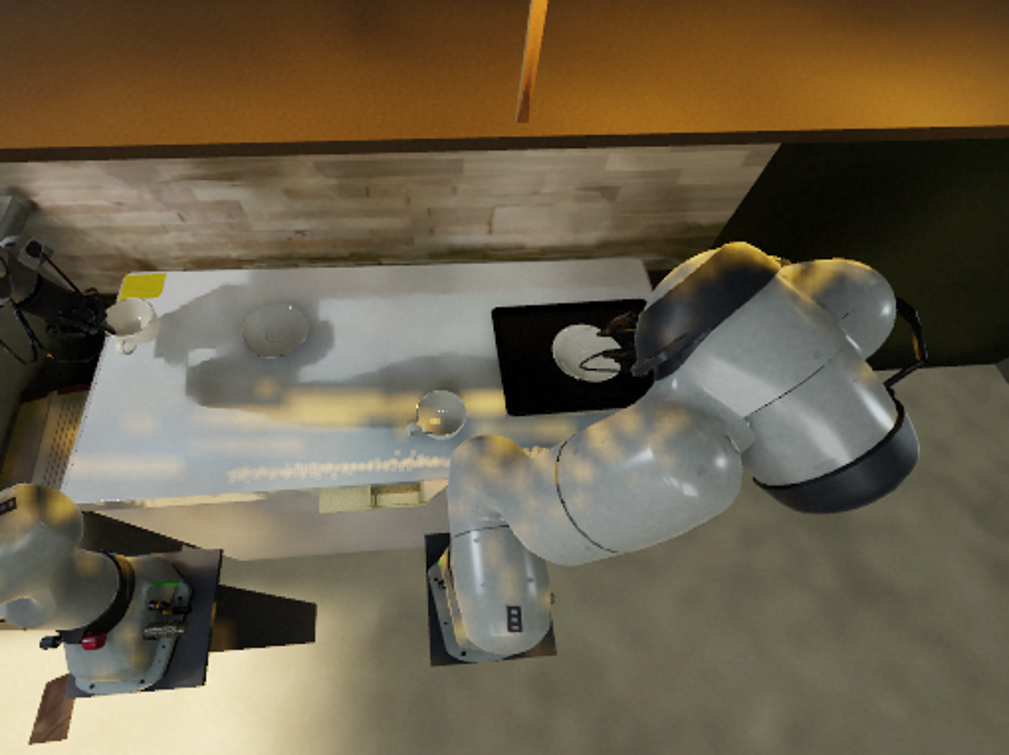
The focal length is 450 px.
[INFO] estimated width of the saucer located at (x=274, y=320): 5.9 inches
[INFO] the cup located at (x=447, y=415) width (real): 4.3 inches
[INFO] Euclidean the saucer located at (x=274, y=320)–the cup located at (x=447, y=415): 19.4 inches
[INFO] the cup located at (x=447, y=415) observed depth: 39.6 inches
